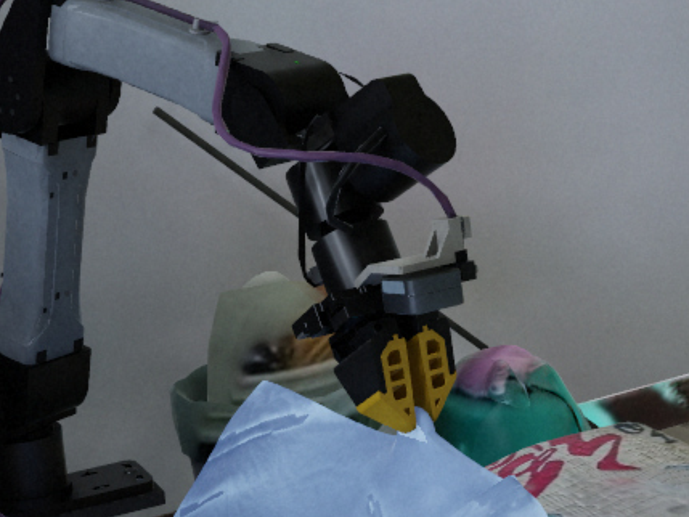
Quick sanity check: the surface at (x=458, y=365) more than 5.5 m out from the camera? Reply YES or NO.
NO
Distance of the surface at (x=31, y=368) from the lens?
The depth is 1.30 m.
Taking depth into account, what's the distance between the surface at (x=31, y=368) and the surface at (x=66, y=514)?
Just about 0.14 m.
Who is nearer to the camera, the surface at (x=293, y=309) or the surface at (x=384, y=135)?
Should be the surface at (x=384, y=135).
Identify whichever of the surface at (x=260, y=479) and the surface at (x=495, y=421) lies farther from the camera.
The surface at (x=495, y=421), it's more distant.
